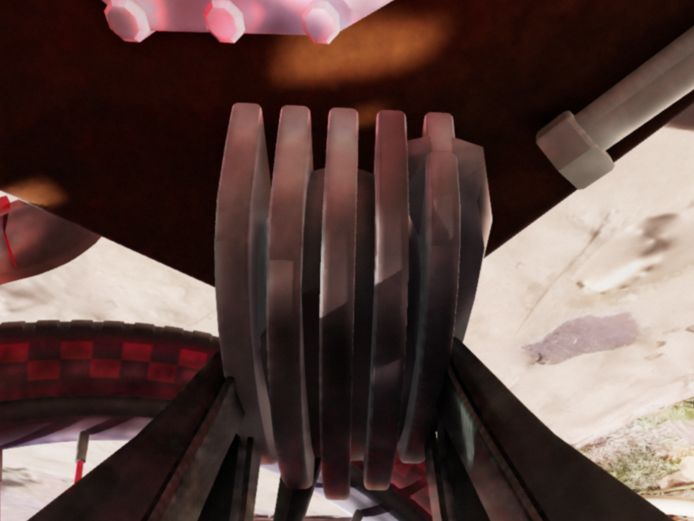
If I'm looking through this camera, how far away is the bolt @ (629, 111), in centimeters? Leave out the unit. 11.3
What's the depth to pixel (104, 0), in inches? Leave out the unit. 3.1
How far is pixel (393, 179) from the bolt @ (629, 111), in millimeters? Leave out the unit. 64
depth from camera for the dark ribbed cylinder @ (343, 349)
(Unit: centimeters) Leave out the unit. 7.6
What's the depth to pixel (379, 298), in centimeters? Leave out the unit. 7.6
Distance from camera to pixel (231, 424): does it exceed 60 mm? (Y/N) Y.
